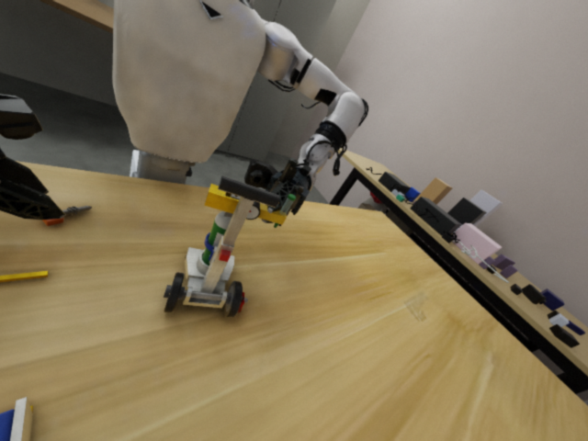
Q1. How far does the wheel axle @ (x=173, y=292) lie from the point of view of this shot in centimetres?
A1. 26.4

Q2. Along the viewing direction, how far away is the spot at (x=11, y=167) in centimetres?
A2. 25.4

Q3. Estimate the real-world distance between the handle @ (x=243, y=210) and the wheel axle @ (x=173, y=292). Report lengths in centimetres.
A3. 12.9

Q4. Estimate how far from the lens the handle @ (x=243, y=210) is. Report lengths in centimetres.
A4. 23.7

